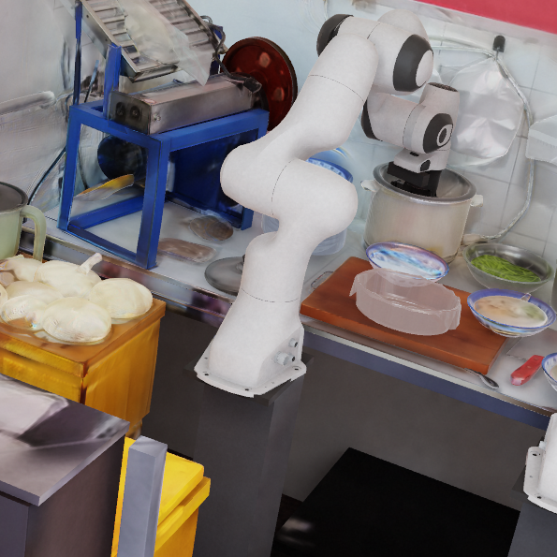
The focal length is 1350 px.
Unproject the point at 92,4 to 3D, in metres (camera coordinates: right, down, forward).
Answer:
(-0.379, -0.558, 2.762)

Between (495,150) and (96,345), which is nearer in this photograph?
(96,345)

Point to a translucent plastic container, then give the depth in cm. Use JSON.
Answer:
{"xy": [400, 293], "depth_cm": 274.7}

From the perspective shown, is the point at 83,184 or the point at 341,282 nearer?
the point at 341,282

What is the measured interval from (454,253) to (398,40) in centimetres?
70.4

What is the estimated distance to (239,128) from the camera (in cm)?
286.5

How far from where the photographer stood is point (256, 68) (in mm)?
2997

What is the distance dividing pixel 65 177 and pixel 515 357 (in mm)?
999

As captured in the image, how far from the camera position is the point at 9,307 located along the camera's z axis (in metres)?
2.536

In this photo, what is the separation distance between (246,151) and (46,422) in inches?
30.87

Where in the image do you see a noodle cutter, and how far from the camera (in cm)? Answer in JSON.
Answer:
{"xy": [211, 111], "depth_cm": 282.6}

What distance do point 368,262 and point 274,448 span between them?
56.5 centimetres

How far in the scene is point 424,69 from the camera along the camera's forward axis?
2418mm

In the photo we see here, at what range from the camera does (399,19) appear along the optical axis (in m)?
2.512

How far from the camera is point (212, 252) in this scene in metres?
2.869

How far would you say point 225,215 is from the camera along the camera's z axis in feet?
10.038

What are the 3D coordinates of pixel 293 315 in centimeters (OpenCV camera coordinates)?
(2.7, 6.7, 241.9)

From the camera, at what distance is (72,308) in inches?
99.62

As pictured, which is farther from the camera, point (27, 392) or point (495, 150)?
point (495, 150)
